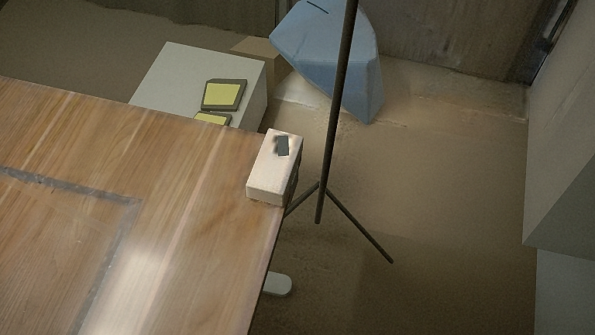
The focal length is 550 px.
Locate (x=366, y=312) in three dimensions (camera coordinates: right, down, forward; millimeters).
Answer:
(225, 477, 1810)

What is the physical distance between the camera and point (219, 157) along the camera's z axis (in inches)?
42.92

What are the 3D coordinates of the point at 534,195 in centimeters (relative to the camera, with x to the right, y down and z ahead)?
(83.7, 9.7, 194.1)

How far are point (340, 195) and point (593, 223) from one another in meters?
0.84

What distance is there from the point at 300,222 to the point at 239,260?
1032mm

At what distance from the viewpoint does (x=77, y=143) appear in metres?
1.10

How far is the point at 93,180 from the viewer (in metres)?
1.06

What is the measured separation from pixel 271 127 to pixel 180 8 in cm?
73.1

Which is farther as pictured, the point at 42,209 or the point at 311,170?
the point at 311,170

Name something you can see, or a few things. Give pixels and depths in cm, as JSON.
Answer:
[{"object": "white box", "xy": [273, 178], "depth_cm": 100.8}]

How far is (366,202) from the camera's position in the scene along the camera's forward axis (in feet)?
6.70

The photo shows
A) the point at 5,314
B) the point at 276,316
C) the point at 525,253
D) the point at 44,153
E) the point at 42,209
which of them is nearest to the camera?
the point at 5,314

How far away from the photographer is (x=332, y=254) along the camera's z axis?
75.75 inches

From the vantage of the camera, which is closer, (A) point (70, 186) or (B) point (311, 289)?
(A) point (70, 186)

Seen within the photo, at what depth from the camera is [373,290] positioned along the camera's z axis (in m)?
1.85

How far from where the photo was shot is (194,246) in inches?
38.66

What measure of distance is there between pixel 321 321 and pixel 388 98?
1002 millimetres

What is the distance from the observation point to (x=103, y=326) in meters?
0.90
